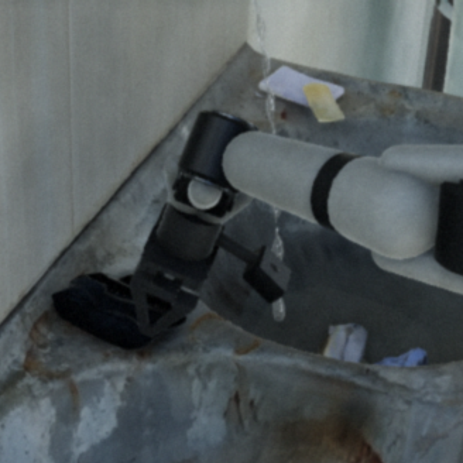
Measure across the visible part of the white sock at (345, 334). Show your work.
Physical span ≈ 4.6 cm
Edges: (328, 326), (359, 341)
Span in pixels = √((359 − 328)² + (341 − 326)²) = 34 px
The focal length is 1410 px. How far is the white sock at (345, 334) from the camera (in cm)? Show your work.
Depth = focal length × physical span ÷ span in pixels = 1410 × 4.6 ÷ 34 = 190.8 cm
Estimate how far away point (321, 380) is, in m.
1.474
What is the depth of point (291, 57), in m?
2.263
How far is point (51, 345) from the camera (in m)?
1.514
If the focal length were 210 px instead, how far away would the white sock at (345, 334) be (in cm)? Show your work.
Depth = focal length × physical span ÷ span in pixels = 210 × 4.6 ÷ 34 = 28.4 cm
